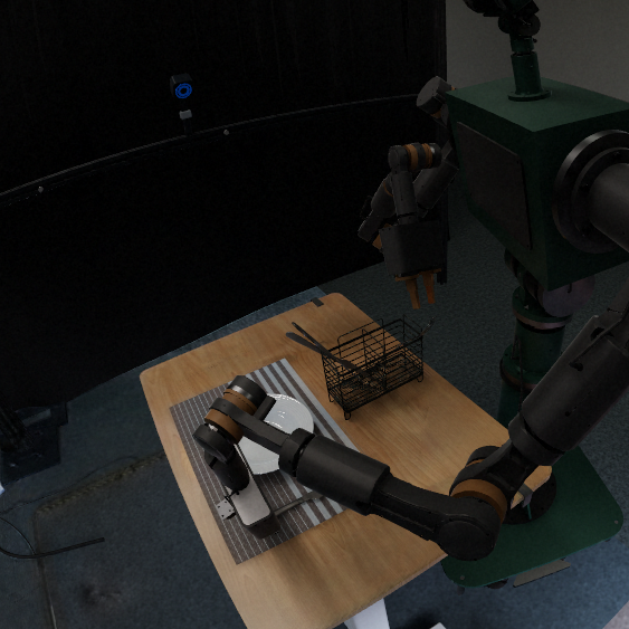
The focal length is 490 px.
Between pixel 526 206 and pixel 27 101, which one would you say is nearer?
pixel 526 206

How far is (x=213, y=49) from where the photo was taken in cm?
188.8

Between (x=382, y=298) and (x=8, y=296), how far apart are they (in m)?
1.780

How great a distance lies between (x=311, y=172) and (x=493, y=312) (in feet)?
3.697

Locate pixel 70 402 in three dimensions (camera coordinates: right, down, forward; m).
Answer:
(-1.167, 0.407, 2.109)

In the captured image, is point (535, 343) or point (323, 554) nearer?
point (323, 554)

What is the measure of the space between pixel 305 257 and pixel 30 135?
4.842 feet

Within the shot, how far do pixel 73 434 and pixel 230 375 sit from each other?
123.2 cm

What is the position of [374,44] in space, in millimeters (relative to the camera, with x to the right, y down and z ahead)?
(252, -1338, 2152)

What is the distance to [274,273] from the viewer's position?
2485 millimetres

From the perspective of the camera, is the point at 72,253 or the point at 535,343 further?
the point at 72,253

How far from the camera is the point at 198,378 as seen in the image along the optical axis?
1.155m

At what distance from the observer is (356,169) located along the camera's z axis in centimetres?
242.7

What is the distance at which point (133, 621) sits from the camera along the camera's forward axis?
122.1cm

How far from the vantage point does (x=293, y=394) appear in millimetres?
1058

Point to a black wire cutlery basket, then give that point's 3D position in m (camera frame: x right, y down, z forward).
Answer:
(382,389), at (0.138, 0.154, 0.986)

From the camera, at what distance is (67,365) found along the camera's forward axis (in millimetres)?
2066

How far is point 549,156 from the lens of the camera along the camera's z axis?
52.1 centimetres
